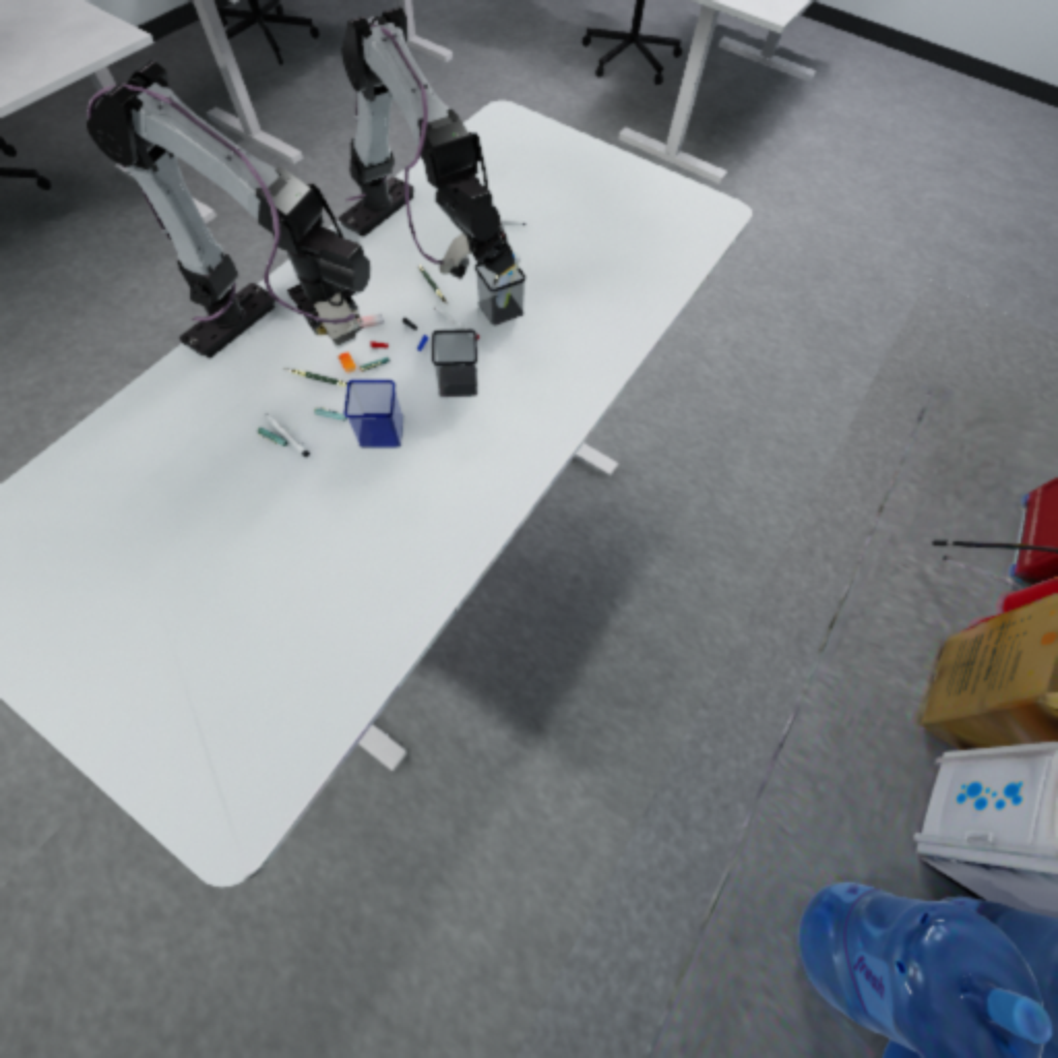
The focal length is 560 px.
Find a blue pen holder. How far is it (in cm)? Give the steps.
Pixel: (385, 428)
Edges: (372, 380), (372, 448)
Span in pixels = 448 - 380 = 68 px
Physical span ≈ 12.4 cm
Depth = focal length × physical span / span in pixels = 560 × 12.4 / 68 = 102.1 cm
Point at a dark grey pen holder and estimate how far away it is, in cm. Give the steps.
Pixel: (461, 350)
Edges: (454, 329), (454, 396)
Span in pixels = 396 - 329 = 67 px
Physical span ≈ 12.5 cm
Depth = focal length × physical span / span in pixels = 560 × 12.5 / 67 = 104.5 cm
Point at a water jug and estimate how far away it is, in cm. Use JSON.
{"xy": [966, 970], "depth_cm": 116.7}
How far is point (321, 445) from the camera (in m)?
1.05
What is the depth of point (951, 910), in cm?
125.1
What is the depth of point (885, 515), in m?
2.19
